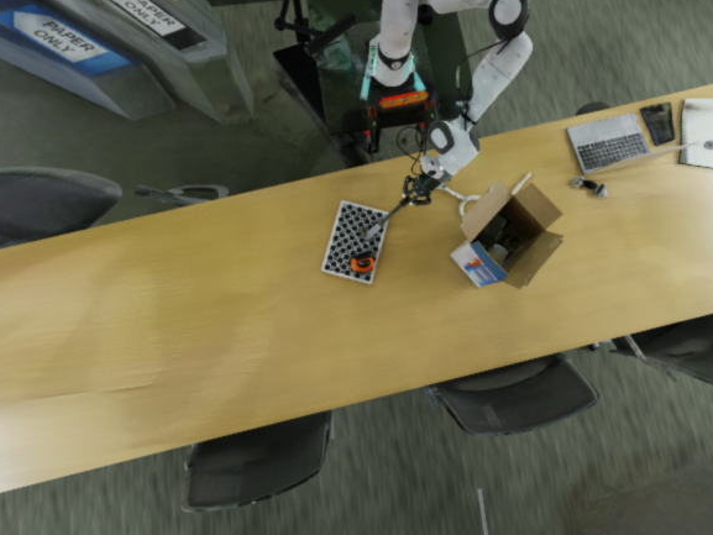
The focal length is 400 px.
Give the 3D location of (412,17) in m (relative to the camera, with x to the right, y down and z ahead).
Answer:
(0.165, -0.744, 1.166)

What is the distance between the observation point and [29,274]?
1.54 m

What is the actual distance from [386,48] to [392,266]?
0.78 meters

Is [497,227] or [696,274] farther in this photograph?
[696,274]

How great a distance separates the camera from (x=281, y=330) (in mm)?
1512

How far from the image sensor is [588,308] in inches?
60.60

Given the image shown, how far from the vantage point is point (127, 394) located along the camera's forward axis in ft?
4.82

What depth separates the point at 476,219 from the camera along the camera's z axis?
132.7cm

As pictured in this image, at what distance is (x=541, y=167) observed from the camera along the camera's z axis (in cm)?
163.3

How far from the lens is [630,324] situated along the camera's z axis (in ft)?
5.02

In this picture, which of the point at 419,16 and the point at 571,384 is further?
the point at 419,16

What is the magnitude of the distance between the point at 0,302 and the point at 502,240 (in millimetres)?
1942

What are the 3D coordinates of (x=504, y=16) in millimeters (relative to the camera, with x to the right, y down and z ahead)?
(400, -677, 1055)

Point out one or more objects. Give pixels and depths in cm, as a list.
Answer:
- white rectangular slab (706, 126): 165.9 cm
- orange bar (399, 103): 152.9 cm
- open laptop (622, 132): 165.1 cm
- black tablet (664, 129): 165.8 cm
- cardboard snack box (535, 245): 133.1 cm

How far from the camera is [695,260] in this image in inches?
62.03

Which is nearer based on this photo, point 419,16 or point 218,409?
point 218,409

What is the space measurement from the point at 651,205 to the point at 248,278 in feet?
5.42

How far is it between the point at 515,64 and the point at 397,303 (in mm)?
885
